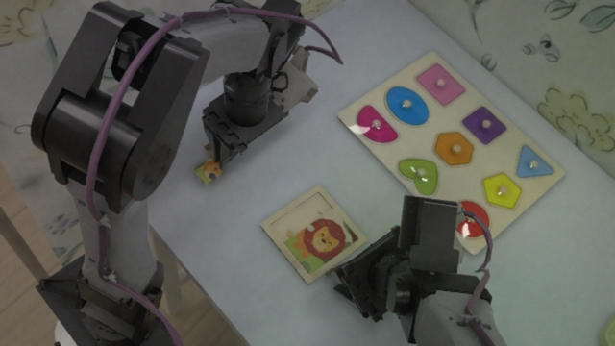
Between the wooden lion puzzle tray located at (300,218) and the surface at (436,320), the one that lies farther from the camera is the wooden lion puzzle tray located at (300,218).
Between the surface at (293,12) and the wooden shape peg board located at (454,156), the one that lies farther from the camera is the wooden shape peg board located at (454,156).
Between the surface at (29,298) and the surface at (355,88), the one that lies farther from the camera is the surface at (29,298).
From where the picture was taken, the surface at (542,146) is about 39.5 inches away.
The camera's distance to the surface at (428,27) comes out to 43.2 inches.
